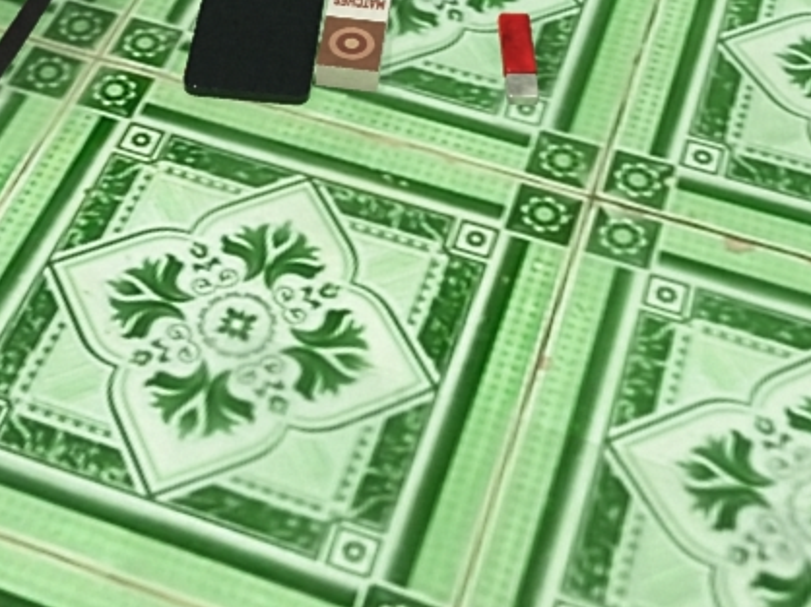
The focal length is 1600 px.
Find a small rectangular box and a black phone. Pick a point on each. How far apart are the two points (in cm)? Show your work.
Small rectangular box: at (344, 28), depth ≈ 135.9 cm
Black phone: at (237, 22), depth ≈ 137.9 cm
Gap in the image plane ≈ 9.1 cm
Depth gap = 137.9 - 135.9 = 2.0 cm
Distance = sqrt(gap in the image plane^2 + depth gap^2) = sqrt(9.1^2 + 2.0^2) = 9.3 cm
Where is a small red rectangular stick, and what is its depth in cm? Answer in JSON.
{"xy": [526, 88], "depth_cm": 132.7}
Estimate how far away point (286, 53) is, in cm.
135.3
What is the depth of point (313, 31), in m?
1.371
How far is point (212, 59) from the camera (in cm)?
134.8
